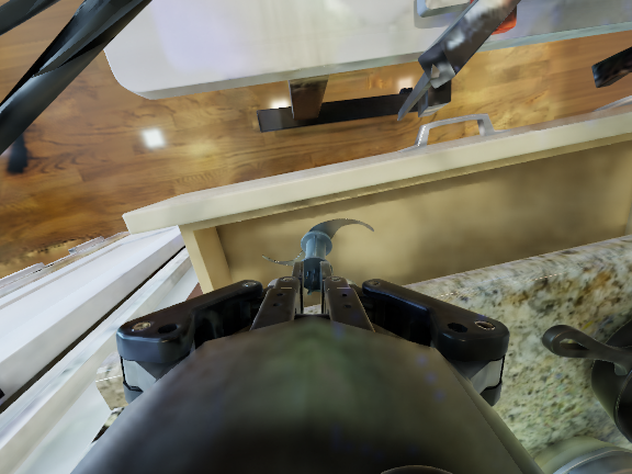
**Question:** Who's farther from the camera here, the surface at <372, 270> or the surface at <135, 353>?
**Answer:** the surface at <372, 270>

**Question:** Compute the depth of the surface at <334, 280> in camera coordinates. (Unit: centimetres) A rough figure will do.
**Answer:** 13 cm

**Question:** In this photo, does the surface at <273, 264> lie less than 20 cm from the point the shot was taken from?
**Answer:** no

**Question:** camera to the surface at <599, 458> distance pls
(Unit: centimetres) A rough figure will do.
**Answer:** 27 cm

**Question:** Is it more than 80 cm from the camera to the surface at <551, 207>?
**Answer:** no

**Question:** depth of the surface at <504, 139>
(Unit: centimetres) A rough figure will do.
**Answer:** 23 cm

**Question:** Please give distance of the surface at <599, 458> from the surface at <273, 264>. (Unit: centimetres) A rough figure will do.
**Answer:** 41 cm

**Question:** What is the true 3D distance from the surface at <135, 353> to the surface at <551, 207> (centimetres)? A rough figure will do.
**Answer:** 49 cm

